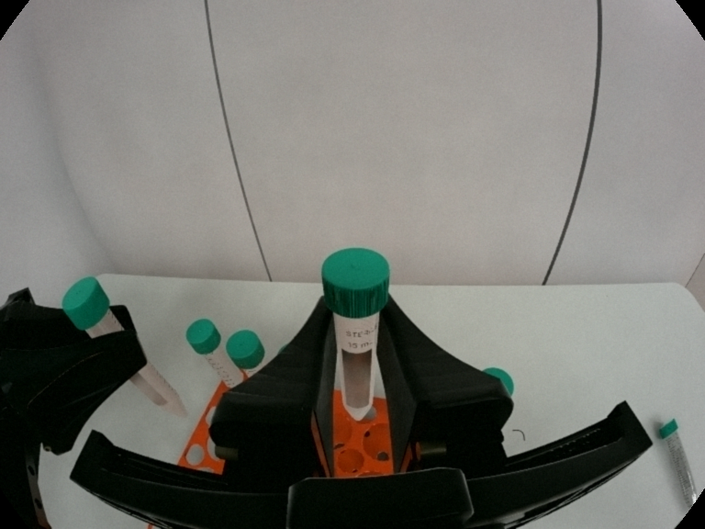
Query: Pixel x=576, y=294 — depth? Reply in plain English.
Result: About 12.4 in from the camera.
Query: between the test tube seen at x=360, y=331 and pixel x=139, y=179 which is further from camera
Reply in plain English.
Result: Pixel x=139, y=179 is deeper.
Query: Which one's nearer, pixel x=264, y=245 or pixel x=435, y=170? Reply in plain English.
Result: Pixel x=435, y=170 is closer to the camera.
